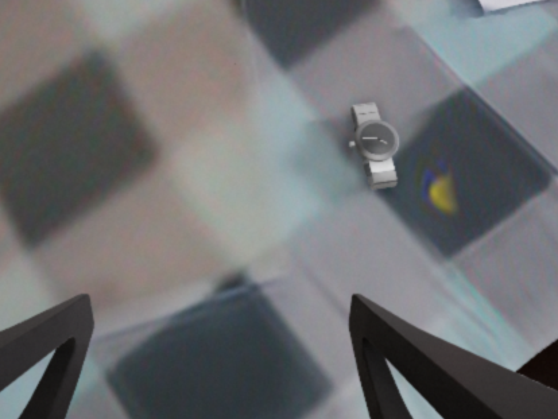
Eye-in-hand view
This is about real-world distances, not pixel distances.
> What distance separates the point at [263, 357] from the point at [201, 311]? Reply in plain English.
The segment joining the point at [263, 357] and the point at [201, 311] has a length of 49 mm.
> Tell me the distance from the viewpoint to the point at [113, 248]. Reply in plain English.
Along the camera's viewing axis, the point at [113, 248] is 262 mm out.
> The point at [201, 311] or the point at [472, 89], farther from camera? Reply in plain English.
Ranking the point at [201, 311] and the point at [472, 89] by depth, the farther comes out as the point at [472, 89].
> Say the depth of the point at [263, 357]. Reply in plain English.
The range from the camera to the point at [263, 357] is 256 mm.
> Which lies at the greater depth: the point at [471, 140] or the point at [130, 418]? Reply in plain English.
Between the point at [471, 140] and the point at [130, 418], the greater distance from the camera belongs to the point at [471, 140].
